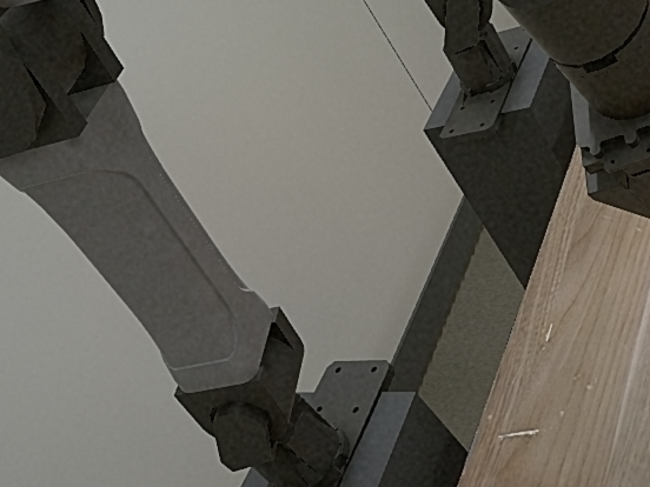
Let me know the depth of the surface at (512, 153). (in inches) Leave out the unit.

35

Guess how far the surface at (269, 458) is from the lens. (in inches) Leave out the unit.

23

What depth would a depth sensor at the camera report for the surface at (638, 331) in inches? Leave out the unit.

22

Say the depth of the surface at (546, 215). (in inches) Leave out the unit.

37

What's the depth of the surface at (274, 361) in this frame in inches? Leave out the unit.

22

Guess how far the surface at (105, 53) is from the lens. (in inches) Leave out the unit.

18

